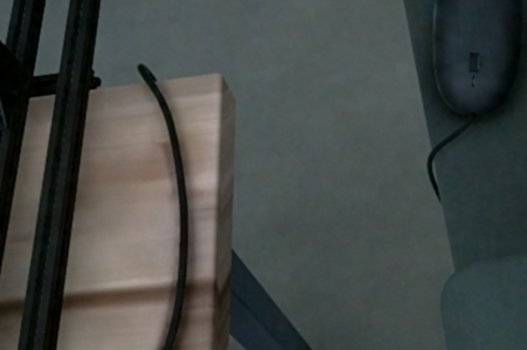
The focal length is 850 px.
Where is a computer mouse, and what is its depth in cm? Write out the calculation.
Position in the image: (476, 82)
Edges: (433, 35), (522, 35)
Span in pixels = 522 - 433 = 89 px
Actual span ≈ 6.0 cm
Depth = focal length × actual span / span in pixels = 850 × 6.0 / 89 = 57.3 cm
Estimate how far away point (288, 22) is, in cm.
177.4
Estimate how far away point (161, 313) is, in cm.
62.2
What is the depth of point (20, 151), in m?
0.705
